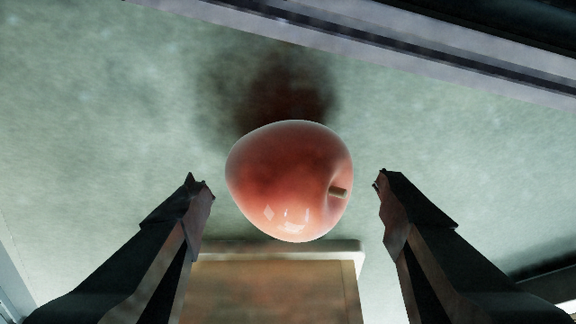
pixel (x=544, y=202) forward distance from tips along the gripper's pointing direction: 4.1 centimeters
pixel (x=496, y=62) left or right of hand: Right
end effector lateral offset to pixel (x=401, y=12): Right: 3.2 centimeters
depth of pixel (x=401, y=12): 10.9 centimeters
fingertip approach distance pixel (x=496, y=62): 1.9 centimeters
